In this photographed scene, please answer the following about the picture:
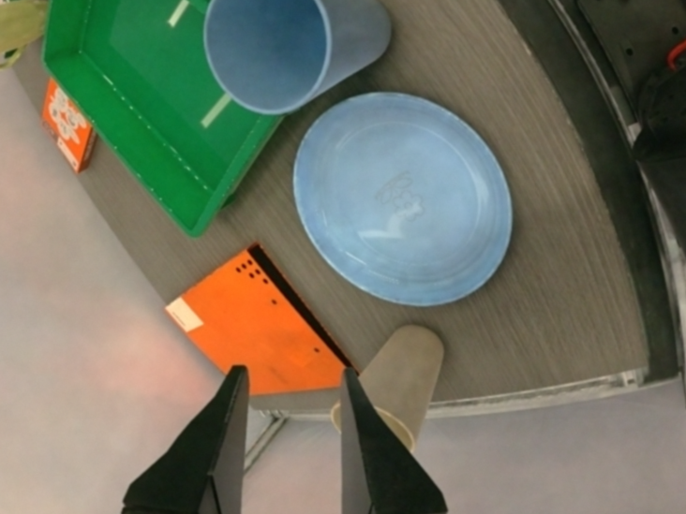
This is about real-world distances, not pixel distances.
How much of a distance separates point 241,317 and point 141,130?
11.64 inches

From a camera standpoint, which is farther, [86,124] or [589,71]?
[86,124]

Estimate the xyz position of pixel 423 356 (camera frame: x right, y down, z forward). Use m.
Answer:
(0.081, 0.098, 0.381)

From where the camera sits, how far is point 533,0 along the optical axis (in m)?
0.224

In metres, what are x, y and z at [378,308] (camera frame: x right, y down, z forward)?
(0.040, 0.058, 0.443)

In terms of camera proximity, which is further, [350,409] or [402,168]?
[402,168]

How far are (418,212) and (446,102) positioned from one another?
0.103 m

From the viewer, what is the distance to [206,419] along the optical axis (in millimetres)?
118

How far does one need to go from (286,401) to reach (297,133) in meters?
0.486

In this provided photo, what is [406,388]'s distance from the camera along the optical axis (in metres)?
0.343

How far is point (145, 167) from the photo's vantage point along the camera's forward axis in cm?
42.6

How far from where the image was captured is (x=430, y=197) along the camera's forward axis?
1.102ft

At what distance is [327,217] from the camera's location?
39.5 centimetres

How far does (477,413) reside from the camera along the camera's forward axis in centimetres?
50.8

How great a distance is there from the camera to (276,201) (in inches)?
16.89

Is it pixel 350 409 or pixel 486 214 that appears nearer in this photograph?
pixel 350 409

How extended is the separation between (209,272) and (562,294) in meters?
0.469
